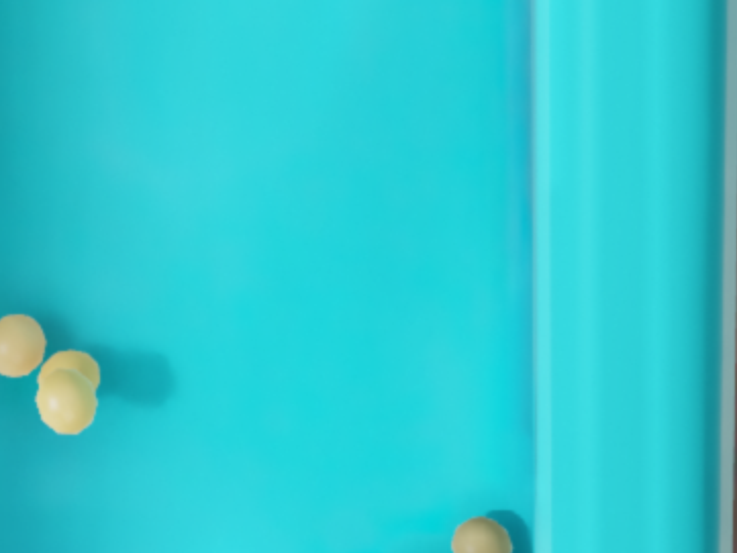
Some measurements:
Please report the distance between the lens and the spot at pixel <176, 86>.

Around 20.3 centimetres.

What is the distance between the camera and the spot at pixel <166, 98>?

Estimated at 20.4 centimetres.

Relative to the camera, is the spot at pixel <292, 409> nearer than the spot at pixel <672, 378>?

no

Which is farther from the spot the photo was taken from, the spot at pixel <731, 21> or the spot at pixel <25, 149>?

I'd go with the spot at pixel <25, 149>.

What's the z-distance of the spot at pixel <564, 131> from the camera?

Around 9.6 centimetres.

